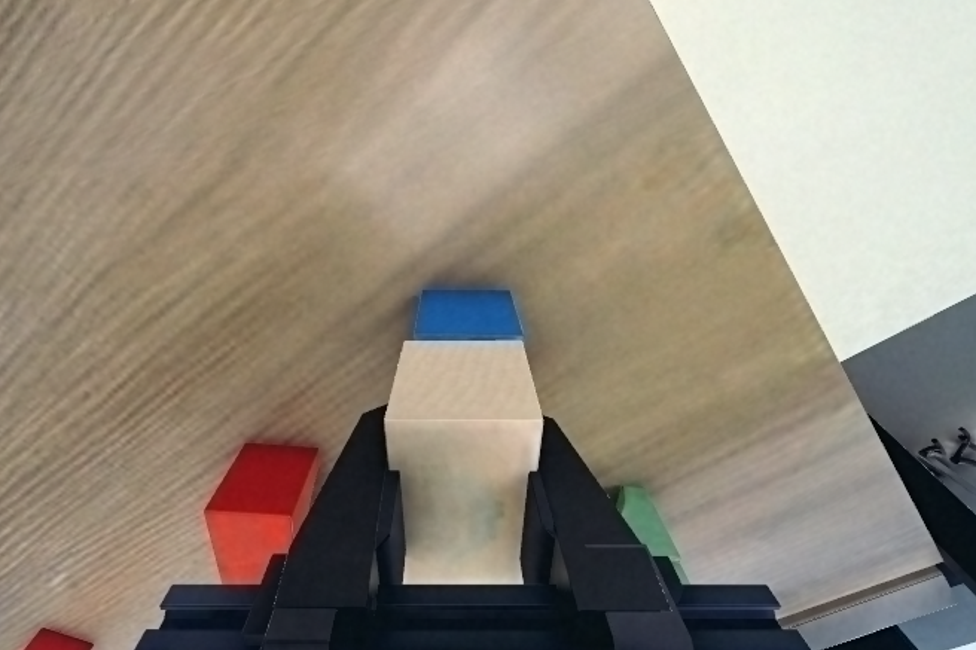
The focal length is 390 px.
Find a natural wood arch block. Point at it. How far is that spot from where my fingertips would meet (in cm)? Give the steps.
Where the fingertips would meet: at (460, 439), depth ≈ 10.3 cm
Natural wood arch block: at (453, 507), depth ≈ 8.2 cm
Ahead = object depth − fingertip depth = 8.2 − 10.3 = -2.1 cm
Right of the fingertips ≈ -0.2 cm
Down from the fingertips ≈ 0.7 cm
Distance = √(ahead² + right² + down²) = √((-2.1)² + (-0.2)² + 0.7²) = 2.2 cm
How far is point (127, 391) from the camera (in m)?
0.148
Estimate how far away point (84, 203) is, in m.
0.119
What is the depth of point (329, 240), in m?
0.123
